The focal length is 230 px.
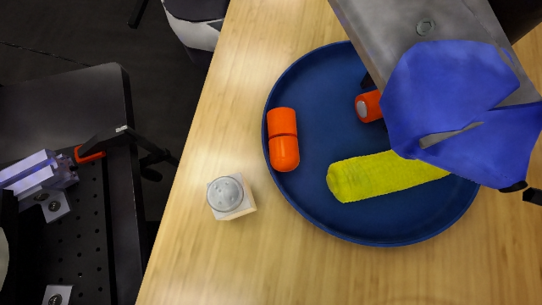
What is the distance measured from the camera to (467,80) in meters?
0.076

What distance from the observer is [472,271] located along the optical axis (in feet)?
0.778

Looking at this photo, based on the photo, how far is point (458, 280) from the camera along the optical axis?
0.771 feet

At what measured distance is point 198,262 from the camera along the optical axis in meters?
0.244

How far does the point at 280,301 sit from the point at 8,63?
1.924 m

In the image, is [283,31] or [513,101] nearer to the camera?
[513,101]

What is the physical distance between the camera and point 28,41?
4.403 feet

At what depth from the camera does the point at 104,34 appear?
1.354 m

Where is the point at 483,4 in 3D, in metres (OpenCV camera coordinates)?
(0.078, -0.054, 0.086)

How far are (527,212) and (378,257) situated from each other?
6.78 inches

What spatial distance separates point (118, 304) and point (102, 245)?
0.269ft

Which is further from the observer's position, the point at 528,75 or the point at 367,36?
the point at 528,75

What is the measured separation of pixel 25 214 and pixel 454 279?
0.551 m

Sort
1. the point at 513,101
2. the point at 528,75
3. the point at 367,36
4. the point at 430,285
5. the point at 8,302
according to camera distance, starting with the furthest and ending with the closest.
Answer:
the point at 528,75
the point at 8,302
the point at 430,285
the point at 367,36
the point at 513,101

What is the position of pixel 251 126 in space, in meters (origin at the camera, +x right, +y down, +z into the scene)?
(-0.024, -0.032, 0.288)

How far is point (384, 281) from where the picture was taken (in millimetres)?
236

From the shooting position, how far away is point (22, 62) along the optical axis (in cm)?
130.1

